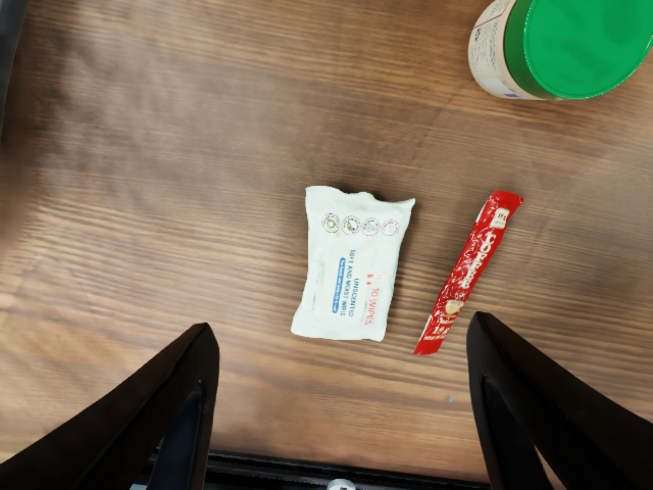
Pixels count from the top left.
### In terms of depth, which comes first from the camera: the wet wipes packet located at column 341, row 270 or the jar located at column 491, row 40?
That's the jar.

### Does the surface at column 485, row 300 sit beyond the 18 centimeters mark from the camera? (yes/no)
yes

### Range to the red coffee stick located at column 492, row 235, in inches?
It's about 11.9 inches away.

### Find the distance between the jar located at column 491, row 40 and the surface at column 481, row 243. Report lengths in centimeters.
It comes to 14.2 centimeters.

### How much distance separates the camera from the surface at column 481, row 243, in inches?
Maybe 12.0 inches.

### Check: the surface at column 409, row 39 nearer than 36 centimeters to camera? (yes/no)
yes

